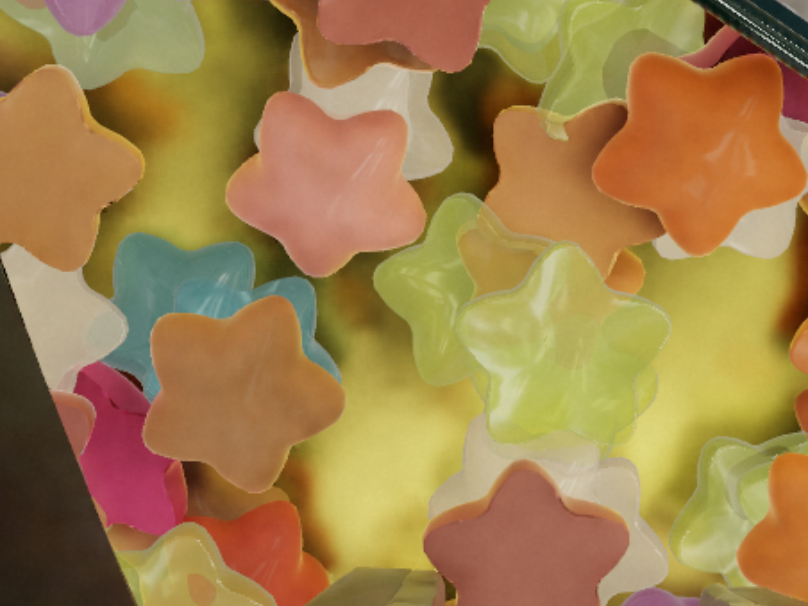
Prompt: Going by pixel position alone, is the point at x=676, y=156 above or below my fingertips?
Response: Above.

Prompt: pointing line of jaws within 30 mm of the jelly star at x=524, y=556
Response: Yes.

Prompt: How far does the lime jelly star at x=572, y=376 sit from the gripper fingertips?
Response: 19 mm.

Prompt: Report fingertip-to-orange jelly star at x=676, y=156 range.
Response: 38 mm.

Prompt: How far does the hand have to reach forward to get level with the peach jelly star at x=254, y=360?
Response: 19 mm.

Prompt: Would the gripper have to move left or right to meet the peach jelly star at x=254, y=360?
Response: Left.

